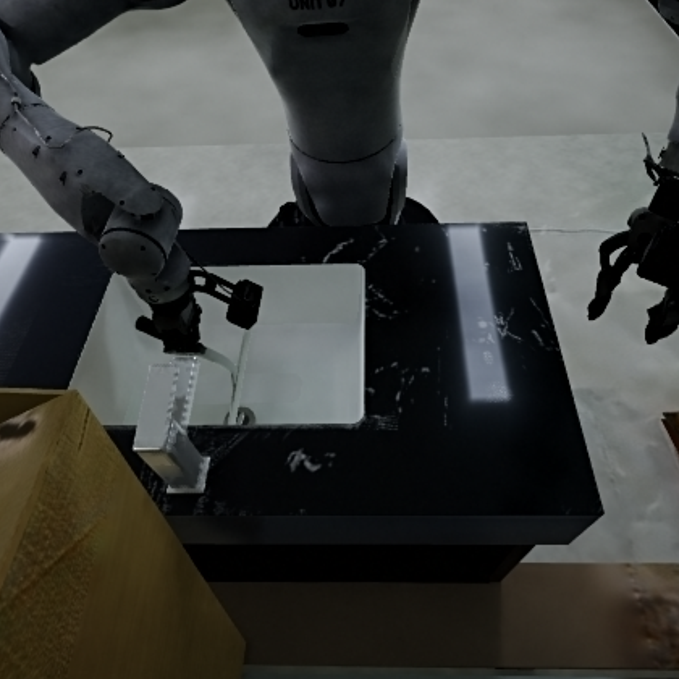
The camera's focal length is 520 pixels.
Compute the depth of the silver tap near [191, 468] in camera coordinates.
634 mm

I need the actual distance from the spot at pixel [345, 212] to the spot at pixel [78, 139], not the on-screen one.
551 mm

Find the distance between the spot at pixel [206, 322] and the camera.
1002 mm

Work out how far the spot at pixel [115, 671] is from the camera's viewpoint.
506 mm

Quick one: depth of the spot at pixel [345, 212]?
1053 mm

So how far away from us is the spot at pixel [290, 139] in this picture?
983 mm

